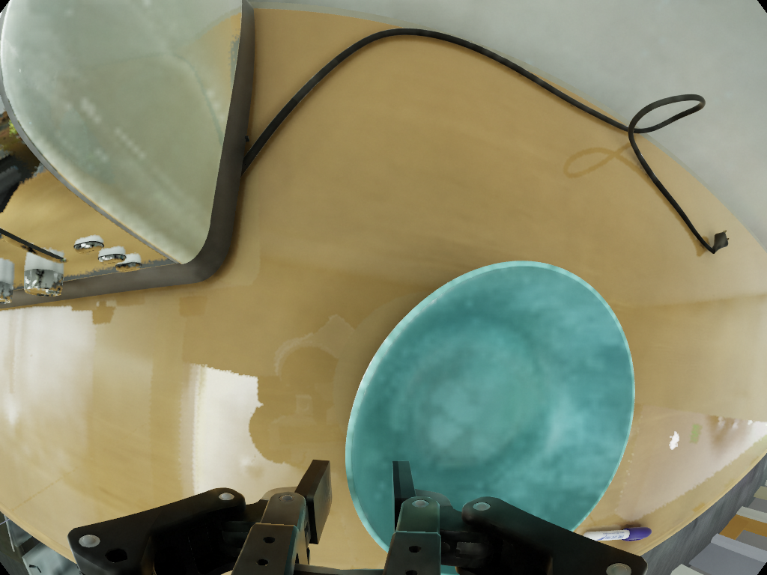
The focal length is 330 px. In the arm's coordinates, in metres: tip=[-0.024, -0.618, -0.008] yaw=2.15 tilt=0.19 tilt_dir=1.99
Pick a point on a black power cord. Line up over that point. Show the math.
Black power cord: at (275, 123)
Going straight down, the gripper lands at: (359, 471)
Gap right in the image ≈ -0.054 m
Gap up in the image ≈ 0.203 m
Image right, in the arm's axes = (cos(yaw), sin(yaw)) = (cos(2.15), sin(2.15)) = (-0.547, 0.837)
Image up, in the arm's axes = (-sin(yaw), cos(yaw)) = (-0.837, -0.547)
Move = gap right × image right + gap up × image up = -0.054 × (-0.547, 0.837) + 0.203 × (-0.837, -0.547) = (-0.140, -0.156) m
Target = tip + move = (-0.024, -0.618) + (-0.140, -0.156) = (-0.164, -0.774) m
Length of the move = √((-0.140)² + (-0.156)²) = 0.210 m
Lined up already (within 0.02 m)? 0.210 ≥ 0.02, so no
